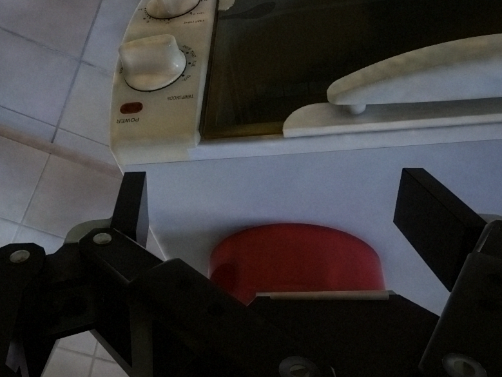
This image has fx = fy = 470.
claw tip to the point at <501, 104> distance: 131 millimetres
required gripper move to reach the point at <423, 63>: 76 millimetres right, 31 millimetres up, 51 millimetres forward
